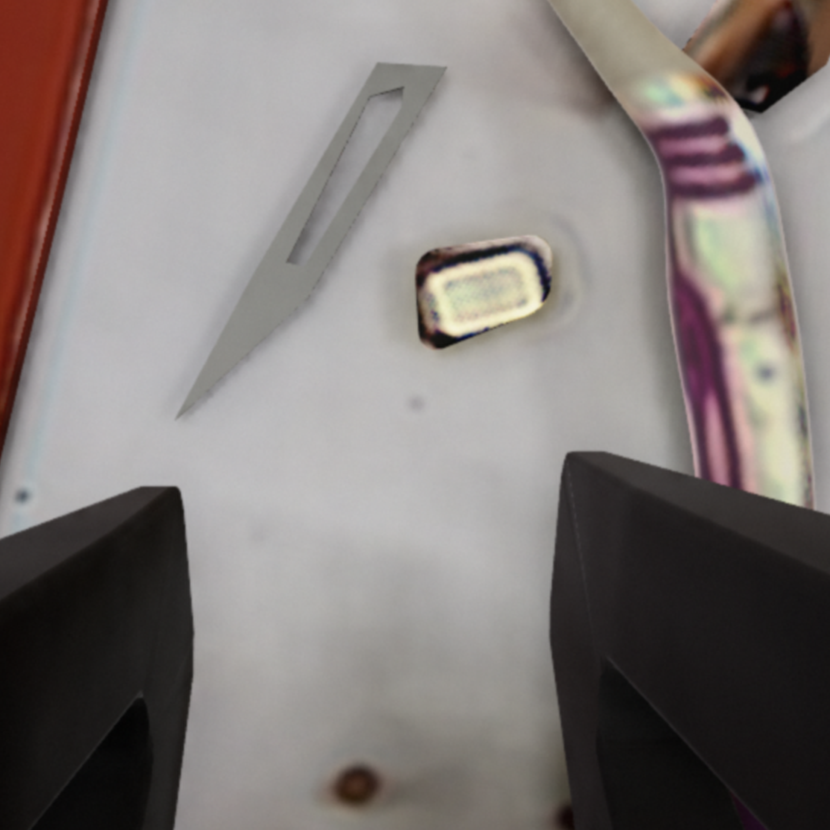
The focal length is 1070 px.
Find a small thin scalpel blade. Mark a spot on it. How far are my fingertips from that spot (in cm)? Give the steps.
Where the fingertips would meet: at (368, 559), depth ≈ 7.3 cm
Small thin scalpel blade: at (278, 294), depth ≈ 10.3 cm
Forward = object depth − fingertip depth = 10.3 − 7.3 = 3.0 cm
Right of the fingertips ≈ -0.9 cm
Down from the fingertips ≈ -2.1 cm
Straight-line distance = √(forward² + right² + down²) = √(3.0² + (-0.9)² + (-2.1)²) = 3.8 cm
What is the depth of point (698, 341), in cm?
9.2
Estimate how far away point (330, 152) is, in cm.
10.2
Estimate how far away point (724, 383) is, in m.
0.09
